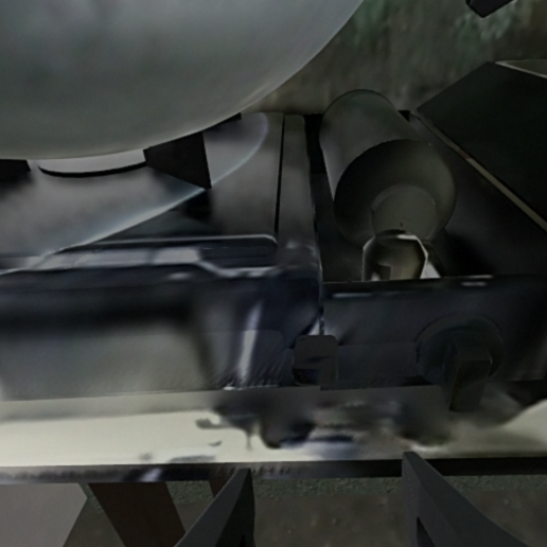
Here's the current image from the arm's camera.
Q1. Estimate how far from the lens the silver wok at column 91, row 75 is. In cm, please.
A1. Roughly 12.7 centimetres

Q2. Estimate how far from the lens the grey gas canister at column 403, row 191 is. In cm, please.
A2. Roughly 19.5 centimetres

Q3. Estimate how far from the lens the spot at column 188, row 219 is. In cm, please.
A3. Roughly 17.0 centimetres

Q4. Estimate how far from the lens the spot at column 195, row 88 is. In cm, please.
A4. Roughly 15.1 centimetres

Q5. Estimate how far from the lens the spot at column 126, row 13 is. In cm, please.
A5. Roughly 11.1 centimetres

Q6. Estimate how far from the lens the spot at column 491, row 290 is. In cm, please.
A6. Roughly 13.9 centimetres

